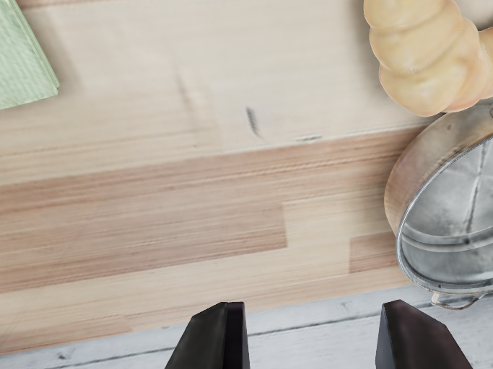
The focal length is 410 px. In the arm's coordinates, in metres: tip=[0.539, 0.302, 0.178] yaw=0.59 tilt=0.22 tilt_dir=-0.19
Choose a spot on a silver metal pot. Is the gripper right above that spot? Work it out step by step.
Silver metal pot: pixel (491, 182)
Where the gripper would land: (274, 137)
Offset right in the picture ≈ 0.098 m
Offset up in the picture ≈ -0.035 m
Picture right, in the arm's axes = (cos(yaw), sin(yaw)) = (cos(0.59), sin(0.59)) = (0.831, 0.556)
Picture up, in the arm's axes = (-sin(yaw), cos(yaw)) = (-0.556, 0.831)
Move = offset right × picture right + offset up × picture up = 0.098 × (0.831, 0.556) + (-0.035) × (-0.556, 0.831) = (0.101, 0.025) m
Target = tip + move = (0.539, 0.302) + (0.101, 0.025) = (0.640, 0.327) m
Distance to move = √(0.101² + 0.025²) = 0.104 m
Lined up (within 0.02 m)? 0.104 ≥ 0.02, so no
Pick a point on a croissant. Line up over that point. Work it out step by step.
Croissant: pixel (465, 72)
Where the gripper would land: (274, 137)
Offset right in the picture ≈ 0.055 m
Offset up in the picture ≈ 0.034 m
Picture right, in the arm's axes = (cos(yaw), sin(yaw)) = (cos(0.59), sin(0.59)) = (0.831, 0.556)
Picture up, in the arm's axes = (-sin(yaw), cos(yaw)) = (-0.556, 0.831)
Move = offset right × picture right + offset up × picture up = 0.055 × (0.831, 0.556) + 0.034 × (-0.556, 0.831) = (0.027, 0.059) m
Target = tip + move = (0.539, 0.302) + (0.027, 0.059) = (0.566, 0.361) m
Distance to move = √(0.027² + 0.059²) = 0.065 m
Lined up to begin with (within 0.02 m)? 0.065 ≥ 0.02, so no
